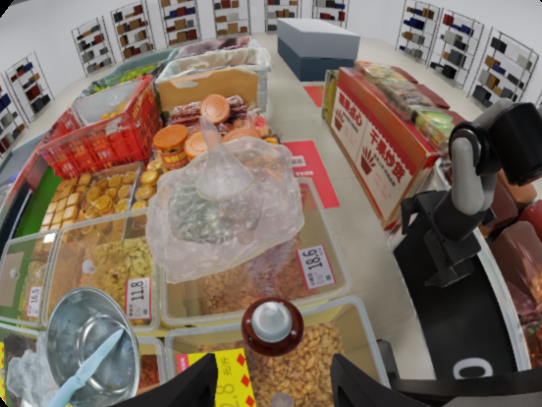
### Along the viewing direction, how far away is the red plastic crate near x=131, y=113? [meters] Round it. Tell me briefly.
The camera is 0.55 metres from the red plastic crate near x=131, y=113.

### Looking at this photo, is the packaged food near x=240, y=114 or pixel x=364, y=238 farther from where the picture was taken? Tell me briefly.
It would be pixel x=364, y=238.

### Measure the straight-line distance from the red plastic crate near x=131, y=113 to pixel x=136, y=406. [meters] Round it. Tell me briefly.
Looks like 0.71 metres.

### Range to pixel x=482, y=197? [meters] Round it. Tell me briefly.
It's 0.17 metres away.

### What's the spatial distance between the packaged food near x=240, y=114 and pixel x=382, y=116? [meters] Round it. Tell me briefly.
Best guess: 0.97 metres.

### please estimate depth for pixel x=382, y=116
[meters] Round it. Tell me briefly.
It's roughly 1.27 metres from the lens.

### distance from camera to pixel x=473, y=132? [meters] Round it. Tell me briefly.
0.15 metres or so.

